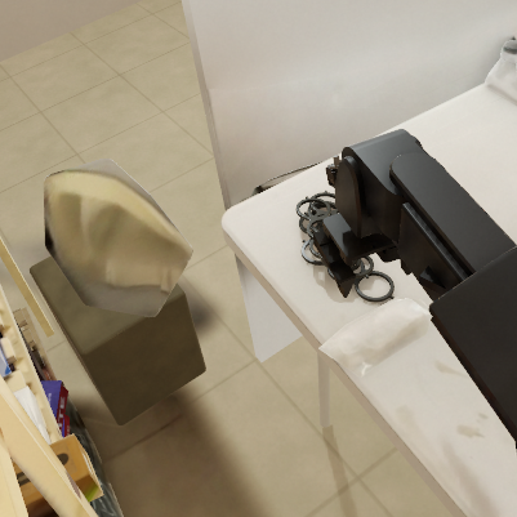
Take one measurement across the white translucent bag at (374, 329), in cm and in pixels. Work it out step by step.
Physical span ≈ 6.9 cm
Opposite edges: (364, 314), (391, 355)
Span in pixels = √((391 − 364)² + (355 − 314)²) = 49 px
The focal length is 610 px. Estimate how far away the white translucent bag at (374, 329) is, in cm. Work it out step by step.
Distance from the camera = focal length × physical span ÷ span in pixels = 610 × 6.9 ÷ 49 = 85.9 cm
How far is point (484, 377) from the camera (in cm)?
38.9
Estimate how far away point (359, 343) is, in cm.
81.0
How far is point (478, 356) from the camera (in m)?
0.397
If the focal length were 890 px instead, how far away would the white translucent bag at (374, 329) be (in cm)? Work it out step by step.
Distance from the camera = focal length × physical span ÷ span in pixels = 890 × 6.9 ÷ 49 = 125.3 cm
